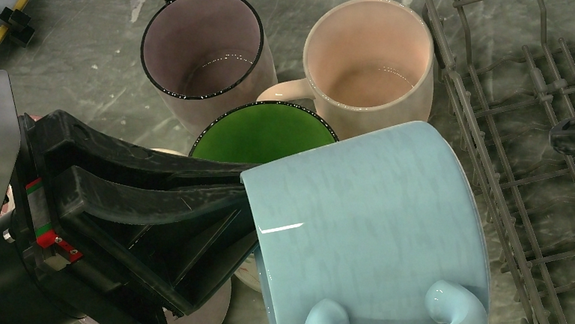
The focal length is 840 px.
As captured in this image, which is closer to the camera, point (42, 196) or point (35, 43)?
point (42, 196)

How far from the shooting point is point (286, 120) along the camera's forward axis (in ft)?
1.827

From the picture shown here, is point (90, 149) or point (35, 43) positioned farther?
point (35, 43)

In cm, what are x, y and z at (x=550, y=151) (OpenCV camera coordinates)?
(19.1, -0.7, 61.3)

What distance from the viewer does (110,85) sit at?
695mm

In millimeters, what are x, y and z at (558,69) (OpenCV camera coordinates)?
(205, -70, 637)

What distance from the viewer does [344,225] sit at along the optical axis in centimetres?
32.4

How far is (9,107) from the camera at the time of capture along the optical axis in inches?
11.32

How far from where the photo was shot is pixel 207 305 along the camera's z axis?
56.2 centimetres

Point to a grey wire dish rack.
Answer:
[541,88]

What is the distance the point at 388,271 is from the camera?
0.321 metres

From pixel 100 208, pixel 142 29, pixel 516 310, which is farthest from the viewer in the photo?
pixel 142 29

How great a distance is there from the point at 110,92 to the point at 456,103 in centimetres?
28.7

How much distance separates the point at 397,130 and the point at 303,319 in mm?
91

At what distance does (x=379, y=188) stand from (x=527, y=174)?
12.27 inches

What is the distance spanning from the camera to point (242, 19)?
62.6 cm

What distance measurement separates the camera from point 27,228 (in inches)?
12.56

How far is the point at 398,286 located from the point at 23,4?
503mm
